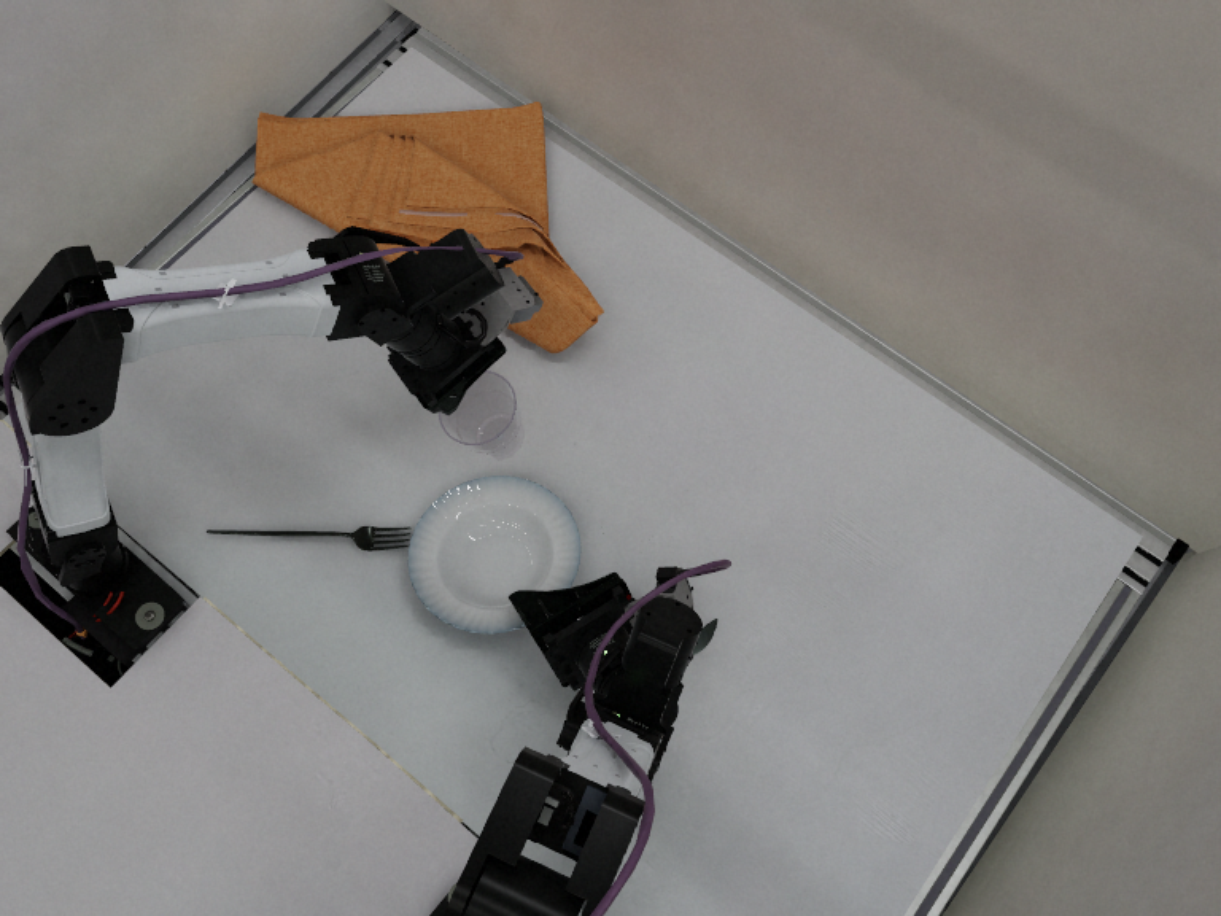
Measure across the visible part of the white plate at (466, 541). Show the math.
True size ≈ 18.1 cm
Opposite edges: (426, 607), (558, 497)
Size in the image = √((558 - 426)² + (607 - 497)²) = 172 px
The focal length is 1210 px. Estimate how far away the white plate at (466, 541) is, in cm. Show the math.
Distance = focal length × true size / size in the image = 1210 × 18.1 / 172 = 127.3 cm
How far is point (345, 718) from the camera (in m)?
1.232
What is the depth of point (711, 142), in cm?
137.9
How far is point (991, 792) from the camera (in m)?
1.229
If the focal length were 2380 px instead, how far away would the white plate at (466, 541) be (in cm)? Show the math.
Distance = focal length × true size / size in the image = 2380 × 18.1 / 172 = 250.5 cm
